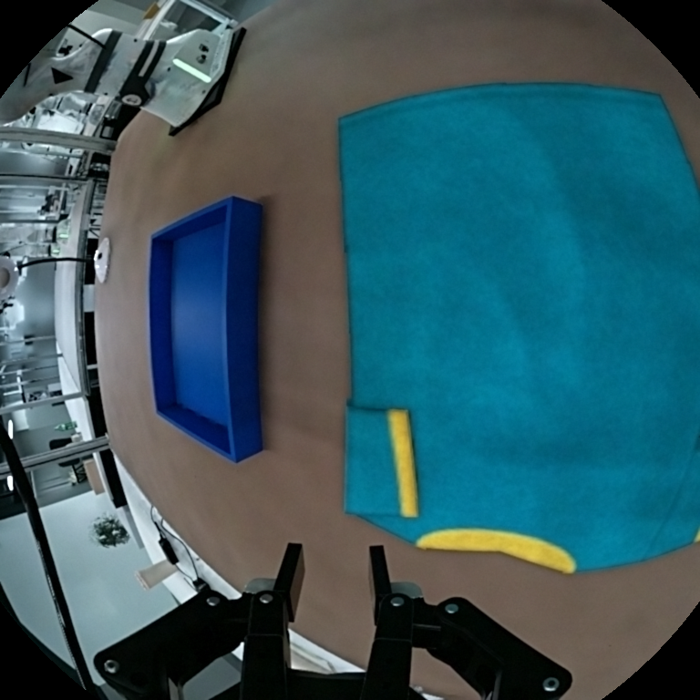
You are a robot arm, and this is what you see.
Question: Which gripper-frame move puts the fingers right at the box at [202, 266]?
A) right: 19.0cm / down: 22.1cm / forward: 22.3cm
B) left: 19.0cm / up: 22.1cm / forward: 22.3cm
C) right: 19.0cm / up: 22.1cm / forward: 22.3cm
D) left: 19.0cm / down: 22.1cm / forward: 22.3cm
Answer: B

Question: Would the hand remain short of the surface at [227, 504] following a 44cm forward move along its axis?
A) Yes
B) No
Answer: B

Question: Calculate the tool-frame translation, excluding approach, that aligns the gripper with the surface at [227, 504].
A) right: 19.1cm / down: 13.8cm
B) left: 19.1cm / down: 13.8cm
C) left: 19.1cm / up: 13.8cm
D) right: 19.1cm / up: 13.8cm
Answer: B

